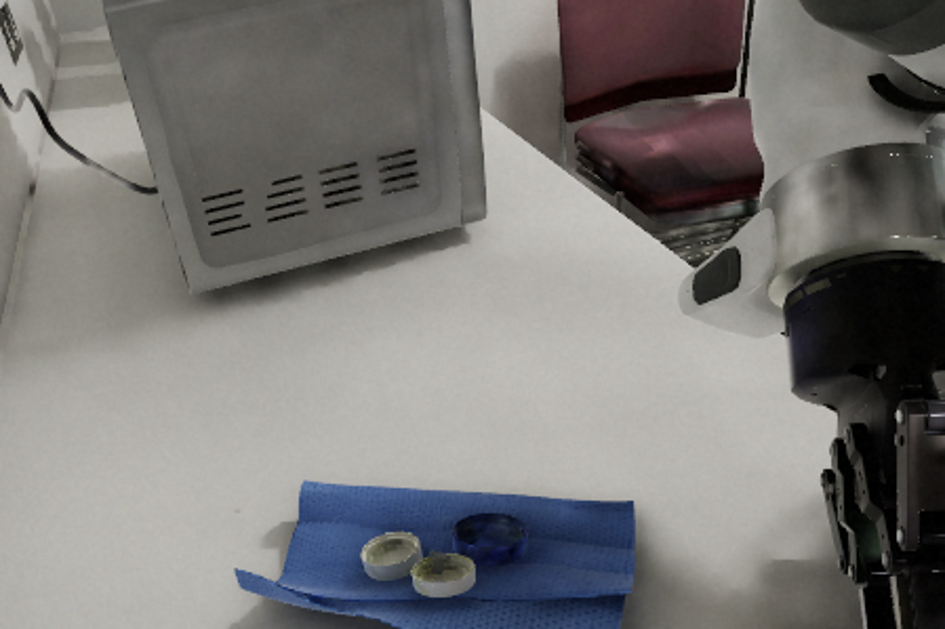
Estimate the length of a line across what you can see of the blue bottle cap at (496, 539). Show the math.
Physical size ≈ 3.8 cm
Edge pixels: (452, 539), (526, 539)
Size in the image = 526 - 452 = 74 px
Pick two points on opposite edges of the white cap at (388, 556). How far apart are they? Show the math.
Physical size ≈ 3.1 cm
Edge pixels: (364, 565), (420, 546)
Size in the image = √((420 - 364)² + (565 - 546)²) = 59 px
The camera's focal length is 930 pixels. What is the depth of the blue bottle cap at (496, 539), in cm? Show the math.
Depth = focal length × physical size / size in the image = 930 × 3.8 / 74 = 47.8 cm
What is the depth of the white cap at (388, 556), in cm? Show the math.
Depth = focal length × physical size / size in the image = 930 × 3.1 / 59 = 48.9 cm
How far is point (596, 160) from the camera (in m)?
2.144
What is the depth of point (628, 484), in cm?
55.3
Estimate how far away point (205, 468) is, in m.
0.627
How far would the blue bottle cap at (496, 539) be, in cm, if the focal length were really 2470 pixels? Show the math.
Depth = focal length × physical size / size in the image = 2470 × 3.8 / 74 = 126.8 cm
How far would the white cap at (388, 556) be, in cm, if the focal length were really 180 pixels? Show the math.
Depth = focal length × physical size / size in the image = 180 × 3.1 / 59 = 9.5 cm
